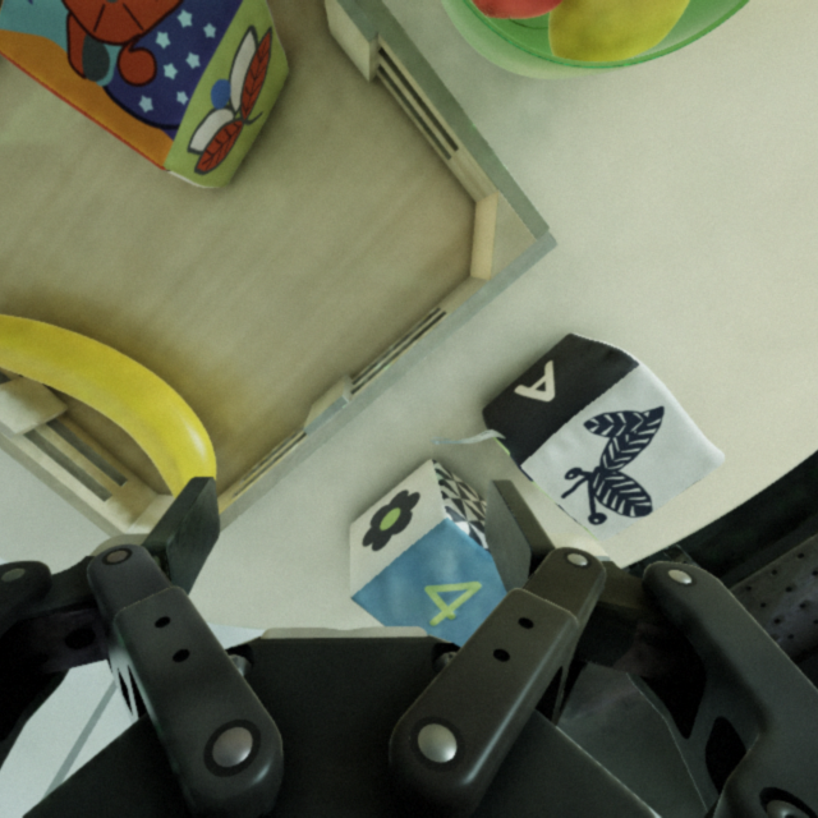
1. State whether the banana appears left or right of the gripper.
Left
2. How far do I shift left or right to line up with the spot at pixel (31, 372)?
18.7cm to the left
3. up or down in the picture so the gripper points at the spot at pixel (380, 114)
Up
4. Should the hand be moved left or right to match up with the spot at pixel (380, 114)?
Right
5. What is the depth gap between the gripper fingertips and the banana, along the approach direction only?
Approx. 11.4cm
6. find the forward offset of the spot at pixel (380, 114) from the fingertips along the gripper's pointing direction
Approx. 15.1cm
